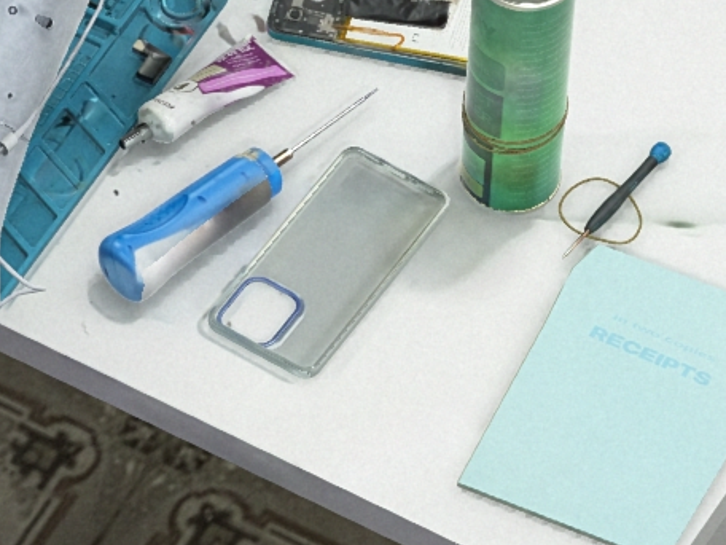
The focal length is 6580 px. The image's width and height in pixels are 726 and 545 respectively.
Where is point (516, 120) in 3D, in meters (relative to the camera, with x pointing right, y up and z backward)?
(0.095, 0.094, -4.059)

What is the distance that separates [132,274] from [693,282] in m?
0.351

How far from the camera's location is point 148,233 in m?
4.068

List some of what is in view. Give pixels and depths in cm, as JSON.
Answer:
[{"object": "green spray can", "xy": [508, 67], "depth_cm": 401.9}, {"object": "black screwdriver", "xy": [604, 215], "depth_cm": 412.5}, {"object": "clear phone case", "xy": [346, 236], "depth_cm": 412.2}]

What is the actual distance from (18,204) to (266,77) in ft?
0.606

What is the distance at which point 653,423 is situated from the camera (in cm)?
403.9

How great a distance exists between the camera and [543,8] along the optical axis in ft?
13.035

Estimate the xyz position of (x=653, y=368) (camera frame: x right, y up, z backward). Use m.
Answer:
(0.180, -0.060, -4.063)

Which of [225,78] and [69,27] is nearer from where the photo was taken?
[69,27]

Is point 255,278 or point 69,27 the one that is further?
point 255,278

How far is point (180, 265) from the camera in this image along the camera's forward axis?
408.2 cm

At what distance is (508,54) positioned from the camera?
4009 mm

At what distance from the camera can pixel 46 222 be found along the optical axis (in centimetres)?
412.1

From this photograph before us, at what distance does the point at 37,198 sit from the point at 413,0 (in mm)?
286

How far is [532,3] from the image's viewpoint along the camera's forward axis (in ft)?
13.029

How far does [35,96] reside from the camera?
3823mm

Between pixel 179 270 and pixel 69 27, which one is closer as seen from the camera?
pixel 69 27

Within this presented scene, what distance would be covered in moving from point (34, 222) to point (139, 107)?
0.110 metres
